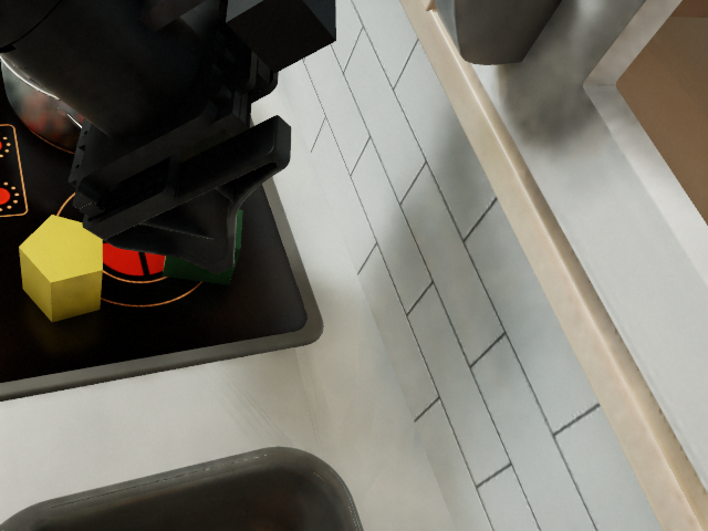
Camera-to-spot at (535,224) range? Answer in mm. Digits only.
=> 154
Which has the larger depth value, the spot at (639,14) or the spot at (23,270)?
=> spot at (23,270)
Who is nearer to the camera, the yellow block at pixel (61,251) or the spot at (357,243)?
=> yellow block at pixel (61,251)
